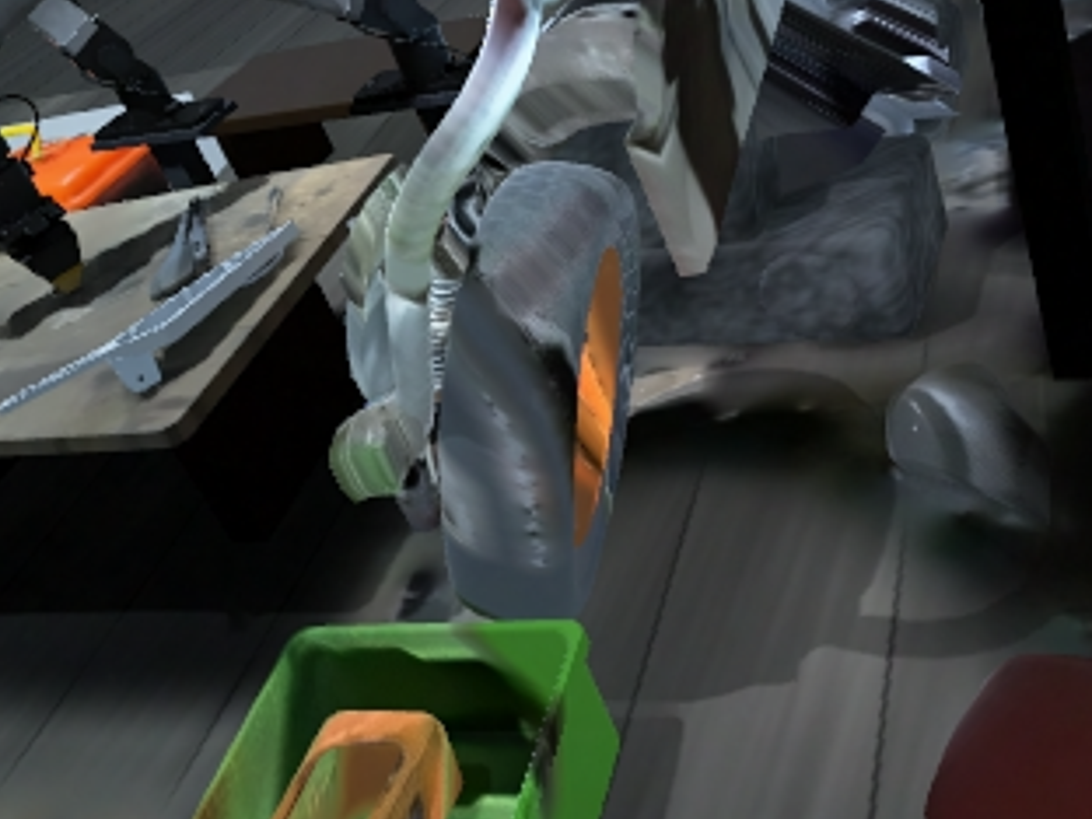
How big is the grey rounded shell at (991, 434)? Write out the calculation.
True size ≈ 15.8 cm
Endpoints: (889, 396), (1053, 457)
Size in the image = sqrt((1053 - 889)^2 + (457 - 396)^2) = 175 px
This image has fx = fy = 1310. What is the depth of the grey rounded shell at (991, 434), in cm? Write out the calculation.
Distance from the camera = focal length * true size / size in the image = 1310 * 15.8 / 175 = 118.3 cm
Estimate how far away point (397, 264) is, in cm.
84.4
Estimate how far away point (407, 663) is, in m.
1.005
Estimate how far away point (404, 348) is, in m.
0.911
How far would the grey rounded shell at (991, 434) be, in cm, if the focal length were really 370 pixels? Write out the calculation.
Distance from the camera = focal length * true size / size in the image = 370 * 15.8 / 175 = 33.4 cm
